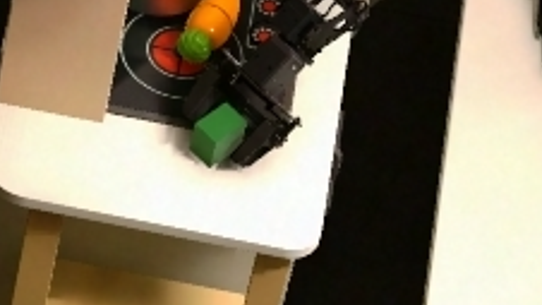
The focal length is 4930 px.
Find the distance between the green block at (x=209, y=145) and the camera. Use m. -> 4.19
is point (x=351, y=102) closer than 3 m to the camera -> no
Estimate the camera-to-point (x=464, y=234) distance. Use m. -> 4.37
